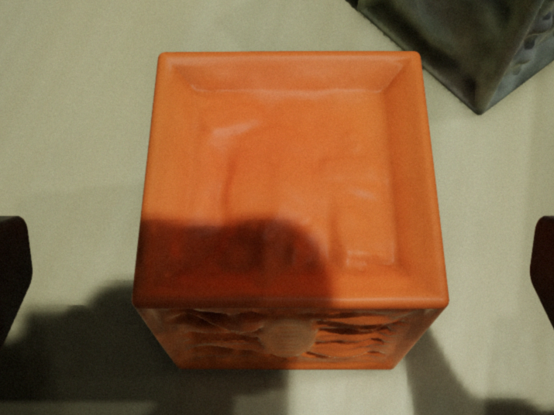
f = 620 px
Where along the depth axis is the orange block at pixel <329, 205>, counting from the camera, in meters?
Looks like 0.114 meters.

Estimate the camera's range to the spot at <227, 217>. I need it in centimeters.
11.4 centimeters.

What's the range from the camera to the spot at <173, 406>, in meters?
Around 0.147 meters.

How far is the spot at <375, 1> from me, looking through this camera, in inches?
Roughly 7.6 inches.

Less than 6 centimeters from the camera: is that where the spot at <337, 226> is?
no

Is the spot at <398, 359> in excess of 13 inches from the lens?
no

